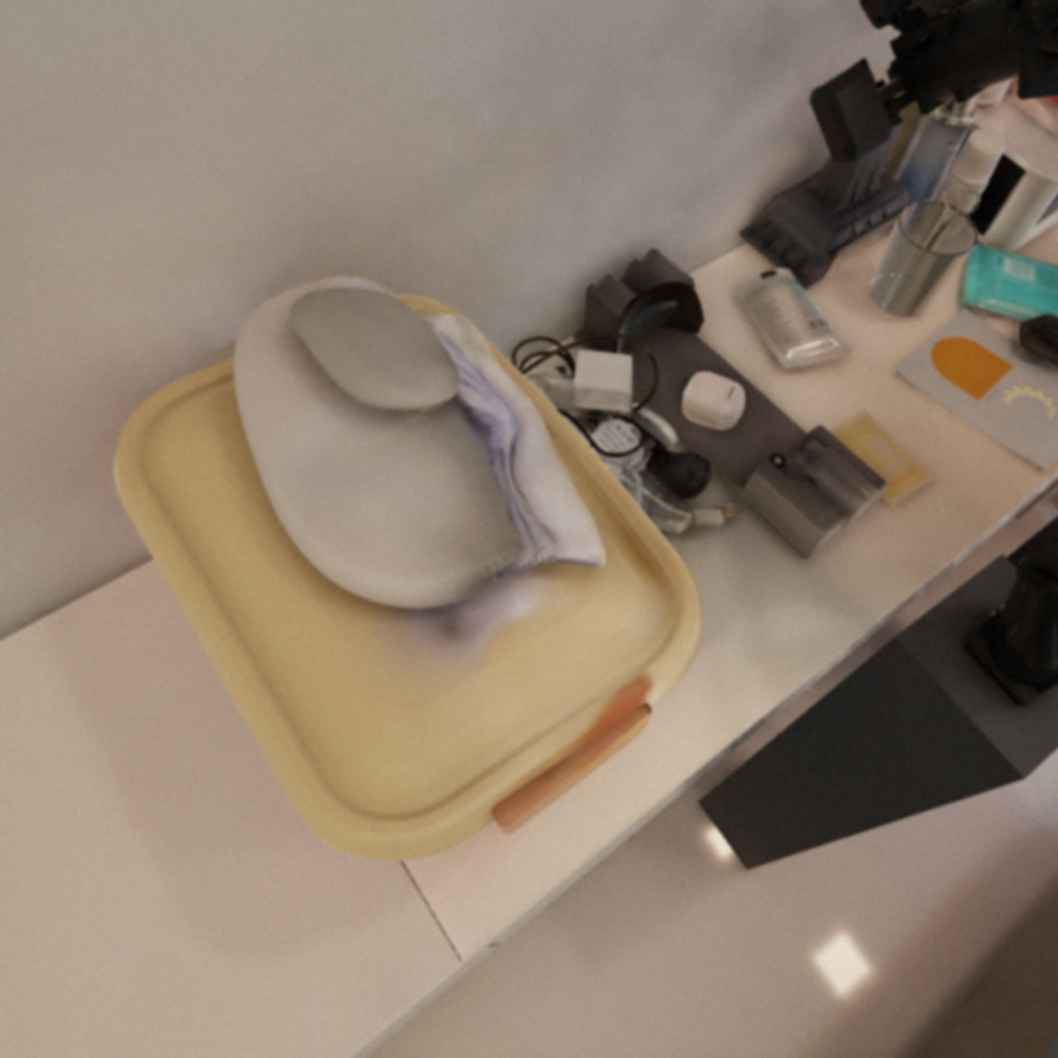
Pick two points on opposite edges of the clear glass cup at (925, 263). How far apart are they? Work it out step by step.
Real span ~ 7.3 cm
Edges: (886, 243), (951, 277)
Span in pixels = sqrt((951 - 886)**2 + (277 - 243)**2) = 73 px
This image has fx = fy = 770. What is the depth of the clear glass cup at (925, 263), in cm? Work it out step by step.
Distance from the camera = focal length * real span / span in pixels = 770 * 7.3 / 73 = 77.0 cm
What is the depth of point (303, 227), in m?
0.507
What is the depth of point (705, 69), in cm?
63.4
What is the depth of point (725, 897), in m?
1.348
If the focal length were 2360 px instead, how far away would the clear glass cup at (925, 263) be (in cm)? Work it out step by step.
Distance from the camera = focal length * real span / span in pixels = 2360 * 7.3 / 73 = 236.0 cm
